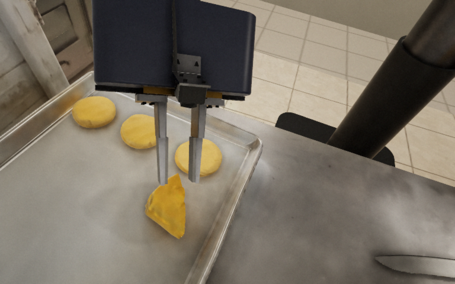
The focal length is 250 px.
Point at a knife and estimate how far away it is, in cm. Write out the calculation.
Position in the image: (410, 264)
Edge pixels: (413, 273), (415, 255)
Size in pixels = sqrt((415 - 413)^2 + (273 - 255)^2) = 18 px
Actual size: about 3.0 cm
Depth = focal length * actual size / size in pixels = 250 * 3.0 / 18 = 41.7 cm
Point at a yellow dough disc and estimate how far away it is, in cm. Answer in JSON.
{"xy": [87, 110], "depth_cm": 47.3}
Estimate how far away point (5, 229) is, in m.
0.343
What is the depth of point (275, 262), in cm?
39.1
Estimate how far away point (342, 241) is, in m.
0.425
